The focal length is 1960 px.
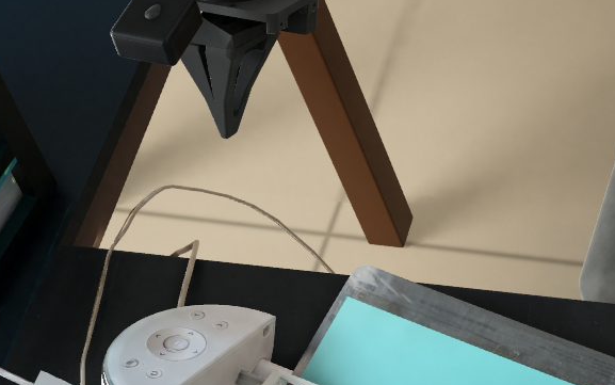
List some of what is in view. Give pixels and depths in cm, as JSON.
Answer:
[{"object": "beige cable", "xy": [182, 294], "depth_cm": 138.2}]

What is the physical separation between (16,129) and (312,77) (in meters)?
0.638

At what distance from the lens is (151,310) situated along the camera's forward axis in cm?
140.4

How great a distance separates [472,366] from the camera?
1.265m

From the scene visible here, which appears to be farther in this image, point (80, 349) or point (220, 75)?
point (80, 349)

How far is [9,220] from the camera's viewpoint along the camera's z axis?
4.816ft

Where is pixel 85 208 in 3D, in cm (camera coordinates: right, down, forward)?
(-17.0, 1.2, 149.6)

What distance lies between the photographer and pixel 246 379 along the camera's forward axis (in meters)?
1.293

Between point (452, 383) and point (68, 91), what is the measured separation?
451mm

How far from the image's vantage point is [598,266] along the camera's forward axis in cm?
194.8

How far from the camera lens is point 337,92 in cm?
203.0

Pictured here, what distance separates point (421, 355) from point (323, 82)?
0.775 m

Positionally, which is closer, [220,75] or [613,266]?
[220,75]

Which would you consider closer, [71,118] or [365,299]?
[365,299]

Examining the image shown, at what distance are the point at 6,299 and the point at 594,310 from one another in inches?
17.20

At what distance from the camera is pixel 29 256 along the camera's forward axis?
1.465 metres

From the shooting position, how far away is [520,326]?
4.178 feet

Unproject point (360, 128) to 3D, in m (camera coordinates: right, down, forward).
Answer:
(0.057, -0.069, 2.100)
